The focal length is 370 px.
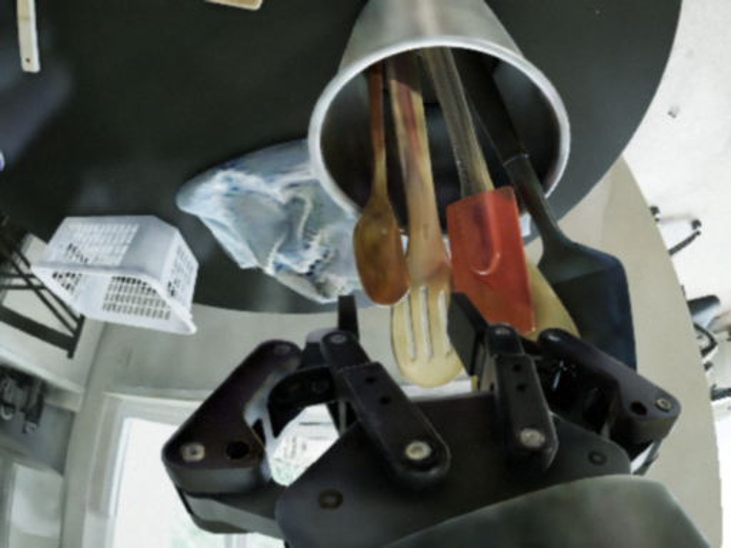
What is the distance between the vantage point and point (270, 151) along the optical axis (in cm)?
37.6

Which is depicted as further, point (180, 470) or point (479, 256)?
point (479, 256)

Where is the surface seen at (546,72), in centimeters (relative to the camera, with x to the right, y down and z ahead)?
(16.5, -18.4, 28.0)

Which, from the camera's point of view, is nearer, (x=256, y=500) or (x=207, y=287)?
(x=256, y=500)

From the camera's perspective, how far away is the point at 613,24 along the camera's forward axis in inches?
8.78

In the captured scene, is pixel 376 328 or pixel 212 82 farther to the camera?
pixel 376 328

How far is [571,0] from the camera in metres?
0.216

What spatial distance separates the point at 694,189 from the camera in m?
1.209

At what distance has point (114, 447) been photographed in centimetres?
139.3

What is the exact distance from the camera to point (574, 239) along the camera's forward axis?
86.6cm

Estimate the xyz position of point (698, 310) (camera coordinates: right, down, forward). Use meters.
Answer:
(1.368, 0.149, 1.104)

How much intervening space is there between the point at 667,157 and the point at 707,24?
1.953 feet

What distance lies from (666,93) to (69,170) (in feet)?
5.279

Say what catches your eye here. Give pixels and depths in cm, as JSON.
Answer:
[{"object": "white plastic basket", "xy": [134, 253], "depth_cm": 45.1}, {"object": "black chair", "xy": [69, 341], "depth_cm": 89.2}, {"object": "red spatula", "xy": [500, 266], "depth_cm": 21.2}, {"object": "brown wooden utensil", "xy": [381, 278], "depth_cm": 23.3}, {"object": "slotted wooden spoon", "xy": [400, 72], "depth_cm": 23.9}]

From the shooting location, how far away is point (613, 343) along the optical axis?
0.175m

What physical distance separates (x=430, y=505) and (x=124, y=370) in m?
1.845

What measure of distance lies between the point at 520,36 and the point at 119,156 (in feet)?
1.548

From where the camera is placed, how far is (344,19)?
0.853ft
